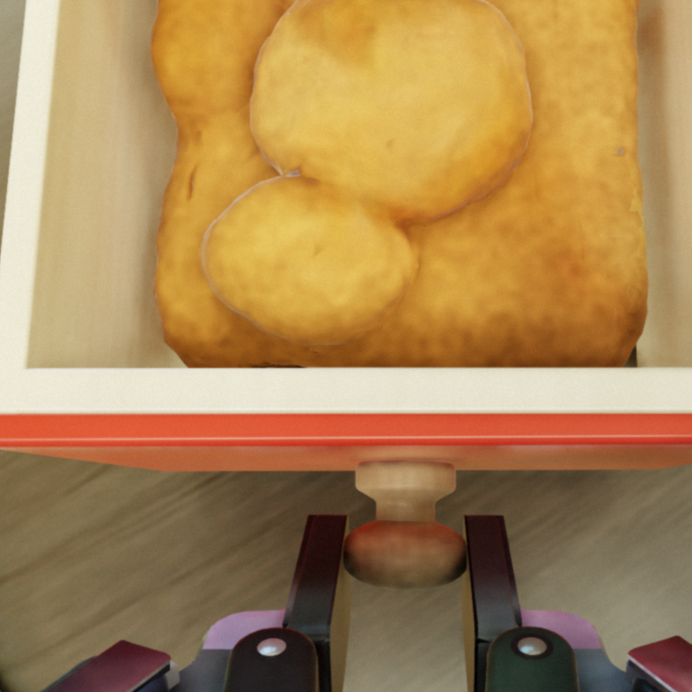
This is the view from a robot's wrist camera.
[request] What's the distance from my viewpoint to point 98,503? In m, please.
[reply] 0.223m
[request] What's the distance from my viewpoint to point 667,145? In m, please.
[reply] 0.174m
[request] What's the distance from my viewpoint to point 81,334? In m, please.
[reply] 0.147m
[request] What's the distance from my viewpoint to point 47,461? In m, please.
[reply] 0.226m
[request] What's the distance from my viewpoint to point 266,31? In m, please.
[reply] 0.166m
[request] What's the distance from my viewpoint to point 335,606? In m, please.
[reply] 0.143m
[request] At what distance from the camera does point 1,165 appear? In m, please.
[reply] 0.241m
